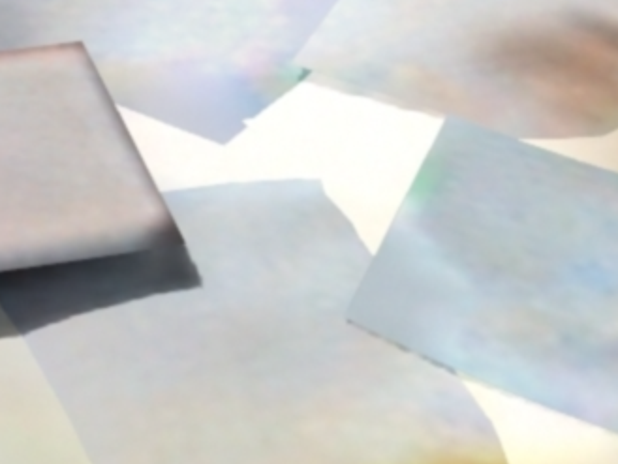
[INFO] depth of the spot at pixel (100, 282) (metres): 0.19
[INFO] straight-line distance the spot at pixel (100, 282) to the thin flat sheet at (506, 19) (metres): 0.08
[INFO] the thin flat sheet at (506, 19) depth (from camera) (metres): 0.24
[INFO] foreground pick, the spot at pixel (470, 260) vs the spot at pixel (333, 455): spot at pixel (333, 455)
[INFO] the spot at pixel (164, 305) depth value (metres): 0.18
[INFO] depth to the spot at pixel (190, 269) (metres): 0.19
